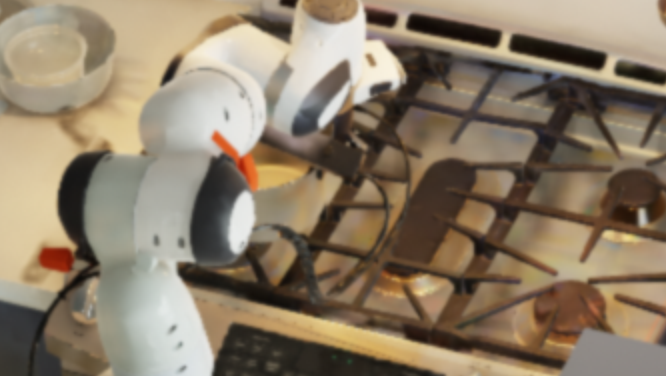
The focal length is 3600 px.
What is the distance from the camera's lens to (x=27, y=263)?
4658mm

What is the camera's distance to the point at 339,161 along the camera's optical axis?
14.087 feet

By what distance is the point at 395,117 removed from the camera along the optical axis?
189.17 inches

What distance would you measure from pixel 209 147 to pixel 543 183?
3.159 ft

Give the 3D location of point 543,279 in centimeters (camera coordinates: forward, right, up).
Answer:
(461.2, 26.9, -11.6)

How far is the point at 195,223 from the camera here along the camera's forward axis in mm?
3813

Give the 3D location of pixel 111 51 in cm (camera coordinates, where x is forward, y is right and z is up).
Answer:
(492.4, -30.3, 18.7)

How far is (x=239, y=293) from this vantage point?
4.544 m

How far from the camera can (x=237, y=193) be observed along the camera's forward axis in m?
3.830

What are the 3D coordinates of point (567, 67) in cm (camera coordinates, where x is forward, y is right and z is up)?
(479.7, 31.1, 16.1)

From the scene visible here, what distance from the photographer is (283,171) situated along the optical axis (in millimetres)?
4623

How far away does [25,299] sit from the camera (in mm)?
4644

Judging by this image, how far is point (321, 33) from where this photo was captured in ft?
13.728
